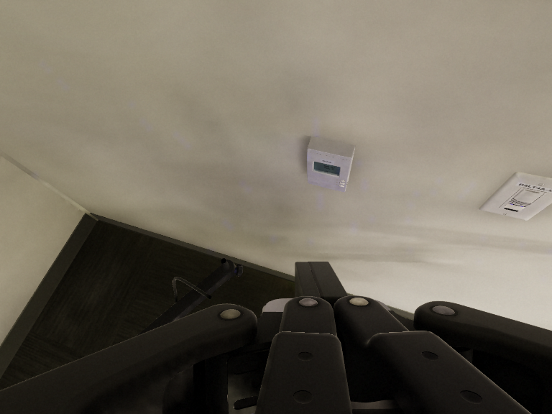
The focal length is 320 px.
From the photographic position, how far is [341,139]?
524 mm

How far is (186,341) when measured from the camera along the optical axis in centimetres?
6.2

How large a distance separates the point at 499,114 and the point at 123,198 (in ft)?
4.022

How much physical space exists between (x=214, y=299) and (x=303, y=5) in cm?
141.7

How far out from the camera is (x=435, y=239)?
28.22 inches

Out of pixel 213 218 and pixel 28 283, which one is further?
pixel 28 283

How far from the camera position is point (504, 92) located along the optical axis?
360 mm

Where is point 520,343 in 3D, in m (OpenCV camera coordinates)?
(0.045, 0.025, 0.060)

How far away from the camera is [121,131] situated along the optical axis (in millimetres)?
757

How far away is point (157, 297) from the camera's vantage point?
159.1cm

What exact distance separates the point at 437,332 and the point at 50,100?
0.910 metres

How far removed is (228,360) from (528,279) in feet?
2.941

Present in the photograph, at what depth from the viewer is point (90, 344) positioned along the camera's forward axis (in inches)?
60.02

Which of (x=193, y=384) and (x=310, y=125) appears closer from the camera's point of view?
(x=193, y=384)

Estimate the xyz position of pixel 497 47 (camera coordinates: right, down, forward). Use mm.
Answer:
(219, -158, 321)

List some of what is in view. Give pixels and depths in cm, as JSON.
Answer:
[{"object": "white rectangular box", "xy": [325, 157], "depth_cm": 53.4}, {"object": "white wall switch", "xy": [514, 193], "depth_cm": 49.2}]

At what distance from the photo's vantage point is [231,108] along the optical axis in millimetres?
548

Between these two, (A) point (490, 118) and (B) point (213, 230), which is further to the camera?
(B) point (213, 230)
